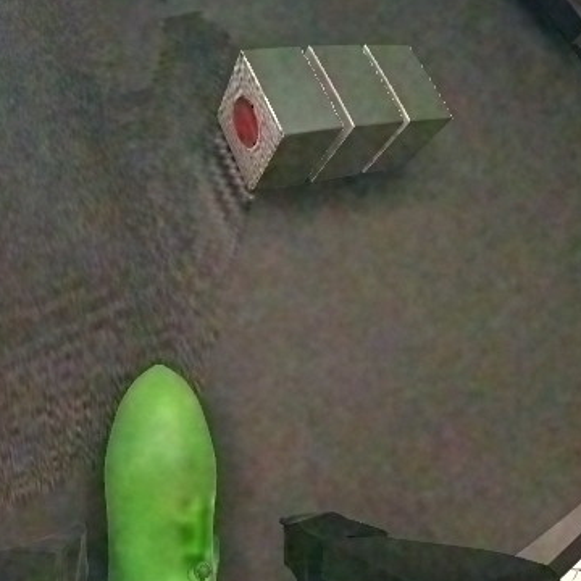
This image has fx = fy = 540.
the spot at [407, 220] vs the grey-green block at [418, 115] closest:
grey-green block at [418, 115]
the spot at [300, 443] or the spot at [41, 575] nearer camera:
spot at [41, 575]
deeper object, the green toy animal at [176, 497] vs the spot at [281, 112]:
spot at [281, 112]
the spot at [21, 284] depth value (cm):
15.0
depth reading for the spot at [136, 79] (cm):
18.9
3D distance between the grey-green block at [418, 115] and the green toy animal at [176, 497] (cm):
14.6
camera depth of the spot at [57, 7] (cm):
18.9
